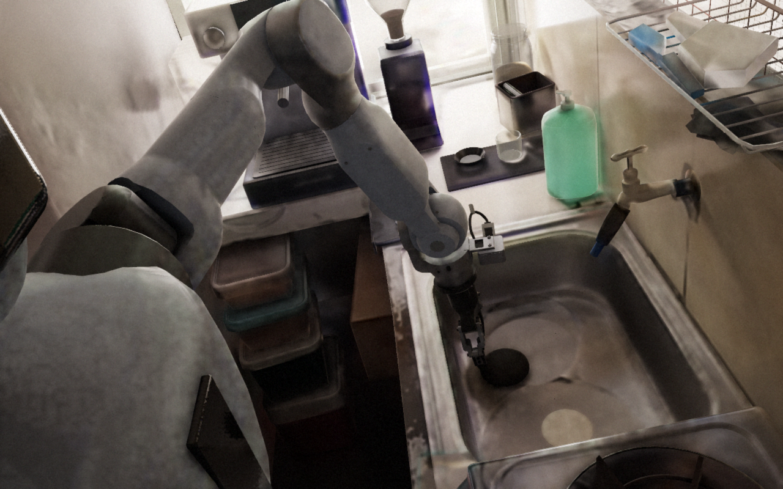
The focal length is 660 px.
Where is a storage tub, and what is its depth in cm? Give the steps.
Pixel: (272, 362)
Endpoints: (239, 360), (322, 336)
Apparent span = √((322 - 239)² + (360 - 336)²) = 86 px
Real span ≈ 21.6 cm
Depth = focal length × real span / apparent span = 660 × 21.6 / 86 = 165.8 cm
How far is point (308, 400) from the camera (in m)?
1.727
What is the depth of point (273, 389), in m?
1.709
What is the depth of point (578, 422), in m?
1.066
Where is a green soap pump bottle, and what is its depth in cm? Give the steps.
Pixel: (563, 132)
Endpoints: (567, 110), (575, 198)
Apparent span = √((575 - 567)² + (198 - 110)²) = 88 px
Real span ≈ 18.1 cm
Depth = focal length × real span / apparent span = 660 × 18.1 / 88 = 135.8 cm
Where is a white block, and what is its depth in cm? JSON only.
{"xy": [715, 63], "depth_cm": 66.5}
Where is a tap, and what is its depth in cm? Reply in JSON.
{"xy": [692, 187], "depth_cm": 88.4}
